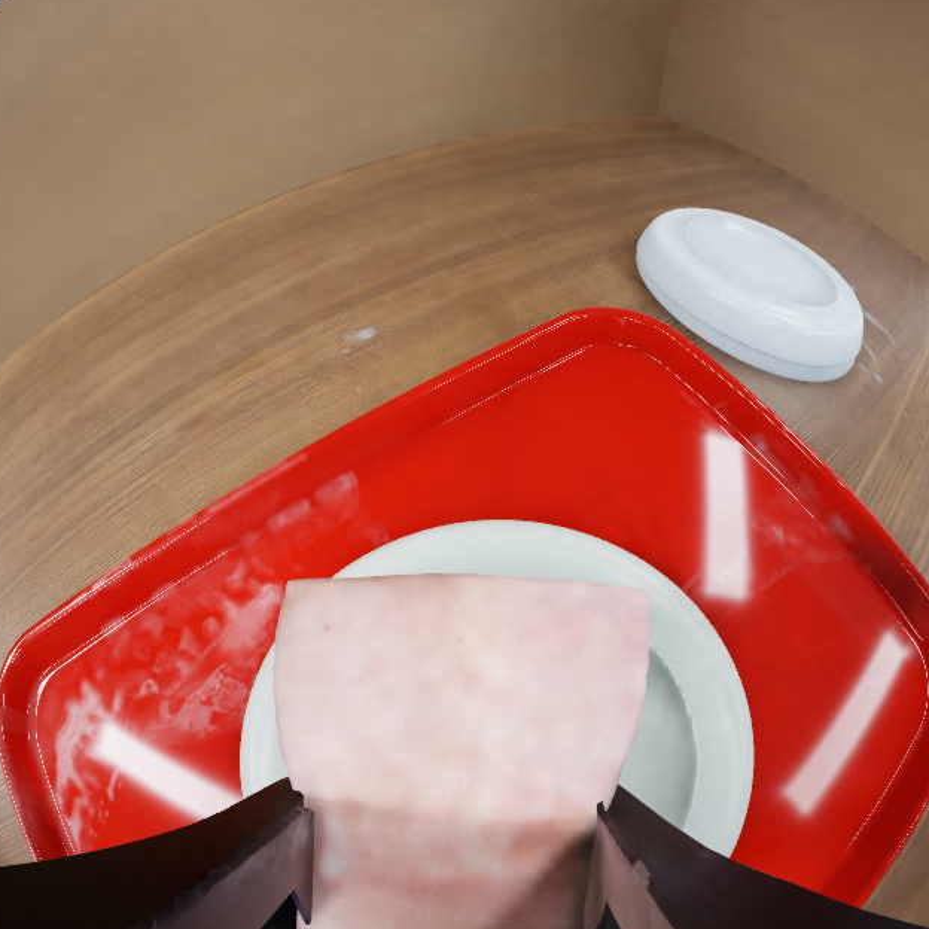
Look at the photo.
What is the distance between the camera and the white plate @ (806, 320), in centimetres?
21.6 cm
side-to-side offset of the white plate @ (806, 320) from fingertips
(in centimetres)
right 19.9 cm
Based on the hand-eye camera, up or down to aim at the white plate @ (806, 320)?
up
